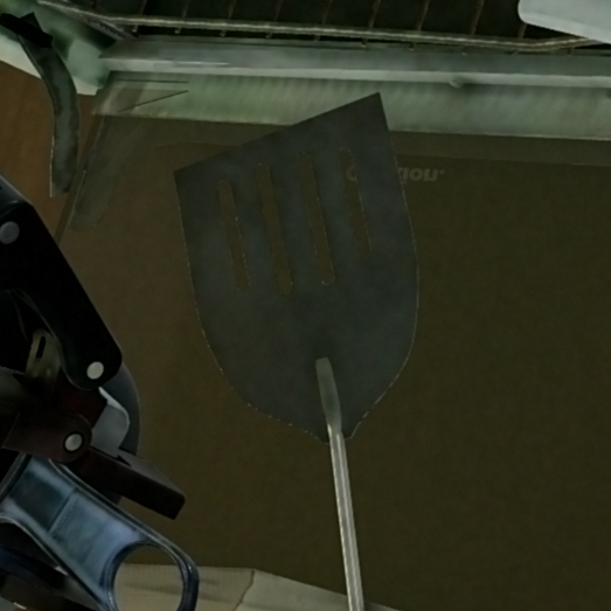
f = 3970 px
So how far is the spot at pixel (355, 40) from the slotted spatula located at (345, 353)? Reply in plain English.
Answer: I'd say 11.7 cm.
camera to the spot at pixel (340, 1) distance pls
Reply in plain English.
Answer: 123.6 cm or so.
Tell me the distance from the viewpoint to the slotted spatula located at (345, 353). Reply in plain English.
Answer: 115.9 cm.
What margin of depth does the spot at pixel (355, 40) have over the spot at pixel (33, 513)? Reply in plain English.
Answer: It's 23.6 cm farther away.
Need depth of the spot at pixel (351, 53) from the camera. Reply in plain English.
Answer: I'd say 120.8 cm.
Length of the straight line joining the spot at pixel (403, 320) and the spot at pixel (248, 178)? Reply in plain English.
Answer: I get 6.5 cm.
